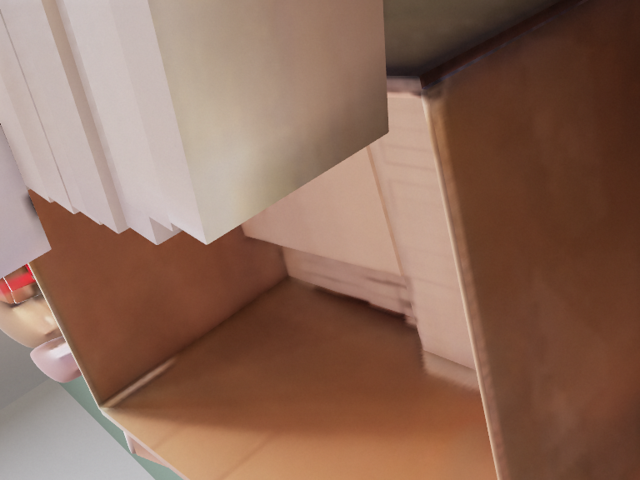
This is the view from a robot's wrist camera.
Question: Is the long rectangular box at pixel (101, 42) in front of the spot at (291, 403), as seen from the camera?
(1) Yes
(2) No
Answer: (1)

Question: Can you tell how far the spot at (328, 450) is from the camera?
(1) 1.345 meters
(2) 0.707 meters
Answer: (2)

Question: Who's farther from the camera here, the spot at (413, 423) or the spot at (487, 38)?
(1) the spot at (487, 38)
(2) the spot at (413, 423)
Answer: (2)

Question: At what distance from the camera does the spot at (90, 261) appear?
(1) 1.638 meters
(2) 0.841 meters
(3) 0.431 meters
Answer: (2)

Question: Can you measure the long rectangular box at pixel (101, 42) to the spot at (90, 261)?
(1) 2.673 meters
(2) 0.398 meters
(3) 1.417 meters
(4) 0.751 meters
Answer: (4)

